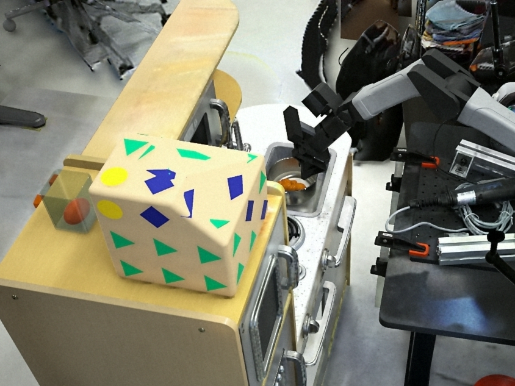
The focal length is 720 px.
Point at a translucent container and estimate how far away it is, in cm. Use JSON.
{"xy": [61, 185], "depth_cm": 112.5}
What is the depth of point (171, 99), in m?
1.371
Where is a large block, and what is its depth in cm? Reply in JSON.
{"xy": [179, 221], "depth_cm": 92.1}
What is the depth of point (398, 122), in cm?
259.6
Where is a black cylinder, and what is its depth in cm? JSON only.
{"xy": [495, 189], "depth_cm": 149.4}
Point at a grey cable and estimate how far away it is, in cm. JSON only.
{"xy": [505, 216], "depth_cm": 147.6}
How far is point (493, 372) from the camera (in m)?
2.084
